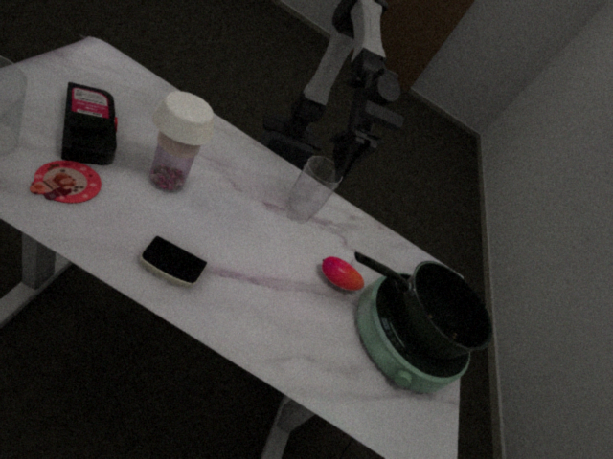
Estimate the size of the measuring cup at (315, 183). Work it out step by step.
True span ≈ 17.0 cm
Edge pixels: (291, 220), (331, 160)
Apparent span = √((331 - 291)² + (220 - 160)²) = 72 px
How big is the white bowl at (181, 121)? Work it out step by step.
True span ≈ 11.1 cm
Edge pixels: (159, 104), (213, 131)
Apparent span = √((213 - 159)² + (131 - 104)²) = 60 px
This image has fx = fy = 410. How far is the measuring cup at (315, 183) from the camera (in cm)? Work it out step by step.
Depth = focal length · true span / apparent span = 410 · 17.0 / 72 = 96.8 cm
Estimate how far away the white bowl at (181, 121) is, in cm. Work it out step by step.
Depth = focal length · true span / apparent span = 410 · 11.1 / 60 = 75.8 cm
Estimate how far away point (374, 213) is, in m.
2.513
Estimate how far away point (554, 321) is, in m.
1.904
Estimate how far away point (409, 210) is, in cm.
272.3
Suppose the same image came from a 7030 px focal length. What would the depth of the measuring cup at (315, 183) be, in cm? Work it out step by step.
Depth = focal length · true span / apparent span = 7030 · 17.0 / 72 = 1659.9 cm
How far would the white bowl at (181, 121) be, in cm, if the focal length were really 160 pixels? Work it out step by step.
Depth = focal length · true span / apparent span = 160 · 11.1 / 60 = 29.6 cm
